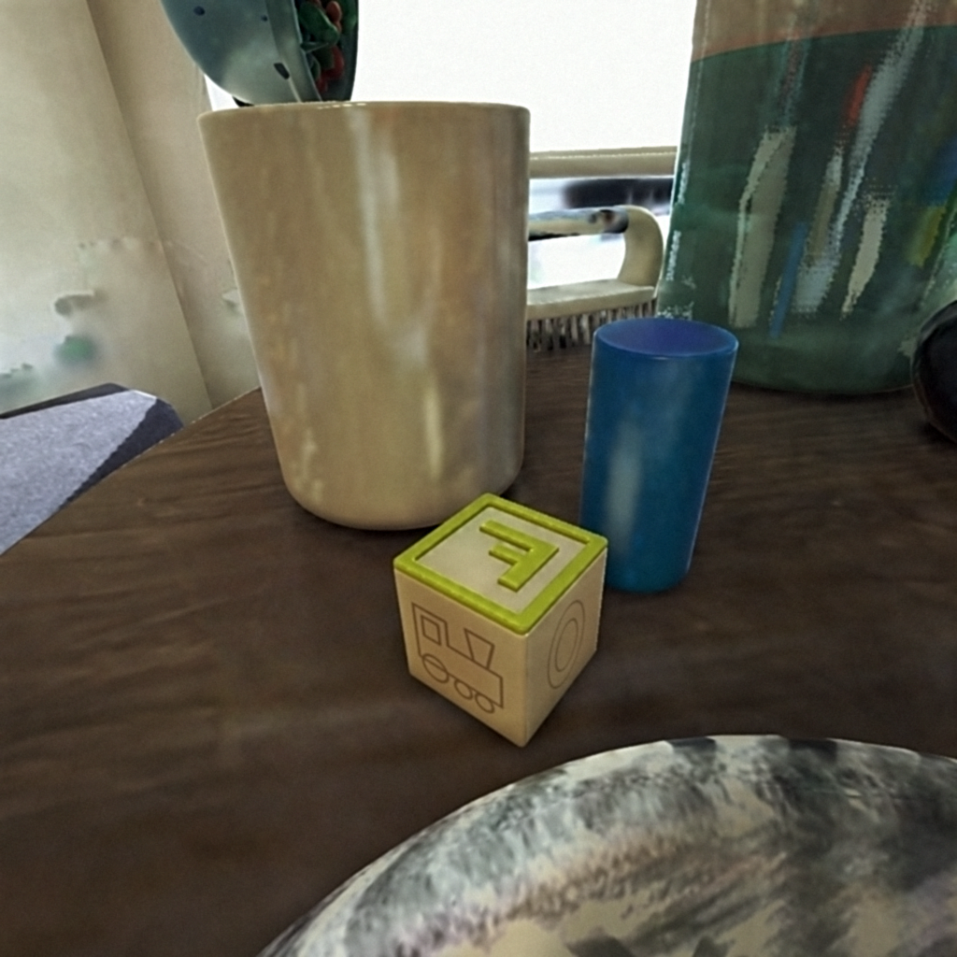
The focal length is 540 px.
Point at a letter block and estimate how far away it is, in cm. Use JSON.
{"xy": [535, 592], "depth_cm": 9.2}
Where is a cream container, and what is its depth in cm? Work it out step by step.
Position in the image: (414, 232)
Edges: (363, 100), (363, 528)
Size in the image = 528 - 100 = 428 px
Real size ≈ 9.8 cm
Depth = focal length · real size / size in the image = 540 · 9.8 / 428 = 12.4 cm
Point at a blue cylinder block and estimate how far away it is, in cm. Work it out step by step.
Position in the image: (664, 478)
Edges: (616, 588), (670, 318)
Size in the image = √((670 - 616)² + (588 - 318)²) = 275 px
Real size ≈ 6.4 cm
Depth = focal length · real size / size in the image = 540 · 6.4 / 275 = 12.6 cm
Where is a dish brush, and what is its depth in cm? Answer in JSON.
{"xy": [639, 287], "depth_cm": 30.9}
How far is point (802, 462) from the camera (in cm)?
18.7
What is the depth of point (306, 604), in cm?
13.4
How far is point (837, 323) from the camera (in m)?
0.215
